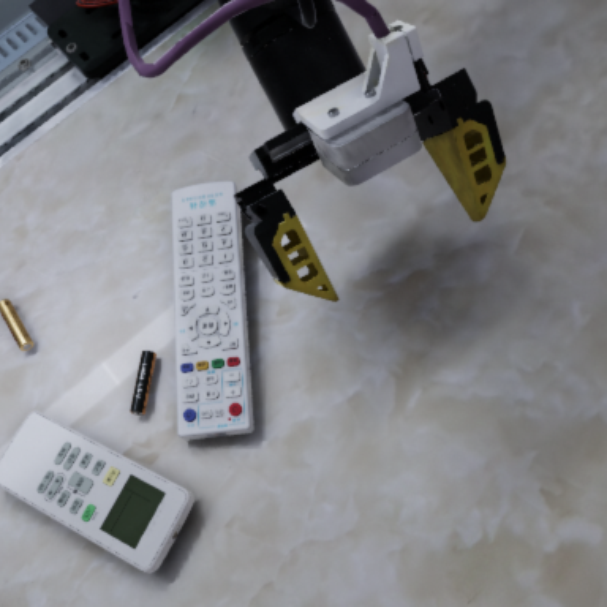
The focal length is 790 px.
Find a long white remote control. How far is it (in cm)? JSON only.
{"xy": [199, 207], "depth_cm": 55.9}
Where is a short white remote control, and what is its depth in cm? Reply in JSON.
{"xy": [124, 527], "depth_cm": 48.2}
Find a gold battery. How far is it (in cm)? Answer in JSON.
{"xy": [24, 337], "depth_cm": 55.7}
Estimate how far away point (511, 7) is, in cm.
60.9
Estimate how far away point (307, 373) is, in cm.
51.8
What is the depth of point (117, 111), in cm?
63.9
